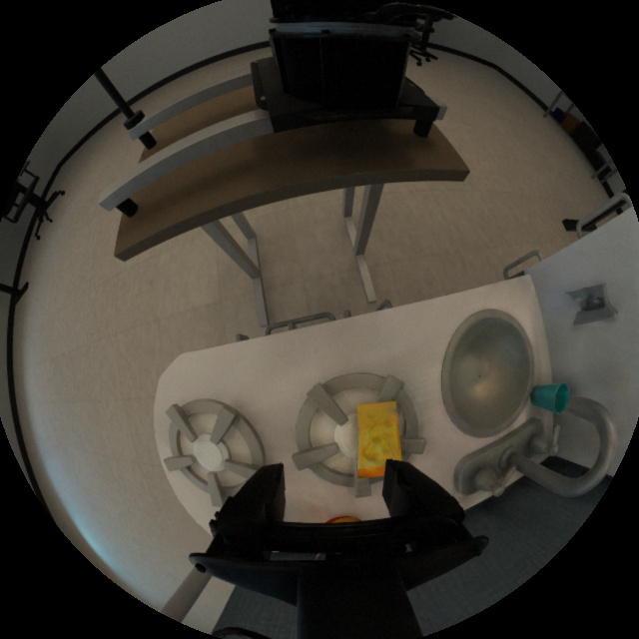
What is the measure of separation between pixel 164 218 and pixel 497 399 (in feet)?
1.530

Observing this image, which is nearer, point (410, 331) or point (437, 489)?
point (437, 489)

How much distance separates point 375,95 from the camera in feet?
0.324

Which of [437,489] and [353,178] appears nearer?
[437,489]

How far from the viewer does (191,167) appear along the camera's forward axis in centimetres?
18.8

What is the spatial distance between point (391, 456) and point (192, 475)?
0.782 feet

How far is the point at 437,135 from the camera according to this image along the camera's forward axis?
0.180 m

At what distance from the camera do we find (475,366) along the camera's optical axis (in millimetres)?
277

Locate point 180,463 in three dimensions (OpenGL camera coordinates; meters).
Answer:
(-0.166, -0.172, -0.201)

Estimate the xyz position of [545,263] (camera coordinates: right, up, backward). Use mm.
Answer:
(311, 78, -200)

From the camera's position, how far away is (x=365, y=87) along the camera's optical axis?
0.092 m

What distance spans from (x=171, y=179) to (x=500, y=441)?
0.504 metres

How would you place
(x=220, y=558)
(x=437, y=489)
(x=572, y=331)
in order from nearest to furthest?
(x=220, y=558), (x=437, y=489), (x=572, y=331)

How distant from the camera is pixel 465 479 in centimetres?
18.8

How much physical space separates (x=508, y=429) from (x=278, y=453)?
0.295 meters

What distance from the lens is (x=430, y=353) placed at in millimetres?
230

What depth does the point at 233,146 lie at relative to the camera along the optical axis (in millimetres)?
188
